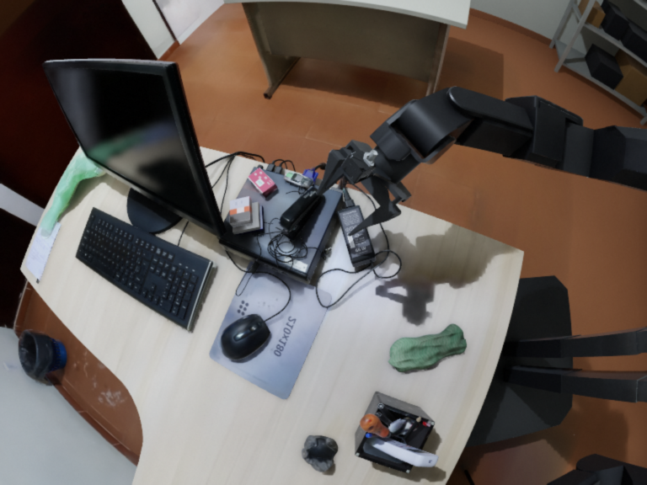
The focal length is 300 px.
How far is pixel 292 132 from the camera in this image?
62.36 inches

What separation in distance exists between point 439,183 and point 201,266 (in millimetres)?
1216

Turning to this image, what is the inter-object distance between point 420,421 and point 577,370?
1.795 ft

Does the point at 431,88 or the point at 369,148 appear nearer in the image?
the point at 369,148

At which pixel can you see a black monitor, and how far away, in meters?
(122, 111), 0.373 meters

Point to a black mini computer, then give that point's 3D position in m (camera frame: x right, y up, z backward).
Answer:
(275,201), at (-0.094, 0.080, -0.577)

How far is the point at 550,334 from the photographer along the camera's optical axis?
879 millimetres

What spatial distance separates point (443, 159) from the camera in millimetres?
1439

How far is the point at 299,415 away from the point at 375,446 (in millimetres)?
154

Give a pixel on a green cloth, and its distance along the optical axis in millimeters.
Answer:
[404,359], 473 millimeters

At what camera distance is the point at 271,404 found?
48.9 cm

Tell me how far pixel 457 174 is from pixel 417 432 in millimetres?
1309

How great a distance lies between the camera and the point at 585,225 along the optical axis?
1235 mm

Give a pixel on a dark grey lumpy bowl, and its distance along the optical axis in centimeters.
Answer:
(319, 449), 45.1 centimeters

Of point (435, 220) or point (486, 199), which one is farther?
point (486, 199)

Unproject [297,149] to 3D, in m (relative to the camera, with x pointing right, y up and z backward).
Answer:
(-0.136, 0.494, -1.542)

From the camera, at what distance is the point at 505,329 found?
1.590 ft

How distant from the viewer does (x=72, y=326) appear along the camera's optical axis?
1.890ft

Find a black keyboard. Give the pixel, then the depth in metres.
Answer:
(152, 278), 0.574 metres

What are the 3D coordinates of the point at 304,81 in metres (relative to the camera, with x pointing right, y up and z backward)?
(-0.120, 1.021, -1.717)

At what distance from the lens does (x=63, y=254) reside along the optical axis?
0.648 m

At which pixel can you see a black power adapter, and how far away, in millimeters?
(362, 250), 535 millimeters

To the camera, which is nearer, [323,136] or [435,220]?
[435,220]
